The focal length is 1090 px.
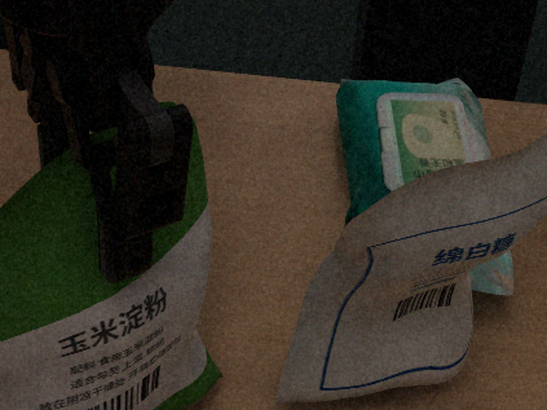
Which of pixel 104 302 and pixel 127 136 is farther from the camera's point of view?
pixel 104 302

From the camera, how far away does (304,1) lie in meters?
2.34

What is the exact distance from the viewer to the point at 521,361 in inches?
25.05

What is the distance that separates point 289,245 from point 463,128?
0.450 ft

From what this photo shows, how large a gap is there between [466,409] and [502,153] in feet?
0.79

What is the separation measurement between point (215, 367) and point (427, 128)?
8.79 inches

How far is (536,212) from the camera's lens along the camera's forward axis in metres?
0.53

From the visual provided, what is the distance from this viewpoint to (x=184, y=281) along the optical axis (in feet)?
1.68

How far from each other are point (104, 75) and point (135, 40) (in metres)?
0.02

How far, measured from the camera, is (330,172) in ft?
2.49

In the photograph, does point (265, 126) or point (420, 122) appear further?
point (265, 126)

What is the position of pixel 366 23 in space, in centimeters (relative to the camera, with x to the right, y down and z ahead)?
(8.0, -15.5, 93.5)

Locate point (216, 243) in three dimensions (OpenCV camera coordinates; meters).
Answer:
(-0.036, 0.025, 0.697)

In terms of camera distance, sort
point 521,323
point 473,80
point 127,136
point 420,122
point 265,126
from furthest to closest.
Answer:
point 473,80 > point 265,126 > point 420,122 > point 521,323 > point 127,136

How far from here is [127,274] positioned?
460 millimetres

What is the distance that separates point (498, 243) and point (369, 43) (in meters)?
0.46

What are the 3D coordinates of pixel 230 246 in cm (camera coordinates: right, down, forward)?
(-2.7, 2.6, 69.6)

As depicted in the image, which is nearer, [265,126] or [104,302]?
[104,302]

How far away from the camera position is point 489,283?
25.37 inches

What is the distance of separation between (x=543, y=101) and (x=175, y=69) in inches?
55.14

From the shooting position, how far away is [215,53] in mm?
2173

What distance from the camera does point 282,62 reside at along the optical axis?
85.08 inches

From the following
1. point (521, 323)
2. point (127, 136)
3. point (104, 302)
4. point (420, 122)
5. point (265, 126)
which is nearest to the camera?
point (127, 136)
